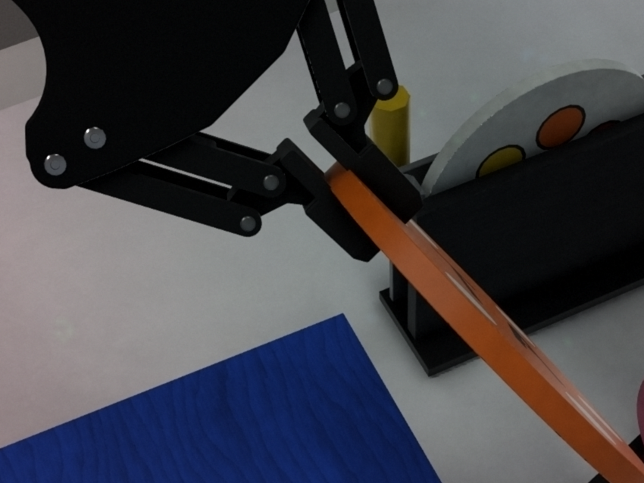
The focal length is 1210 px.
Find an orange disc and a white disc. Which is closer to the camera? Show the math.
Orange disc: at (491, 321), depth ≈ 24.2 cm
White disc: at (497, 138), depth ≈ 43.0 cm
Depths: 24.2 < 43.0
Answer: orange disc
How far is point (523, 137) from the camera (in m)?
0.436
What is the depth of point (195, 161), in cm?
26.2
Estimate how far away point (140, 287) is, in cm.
52.1
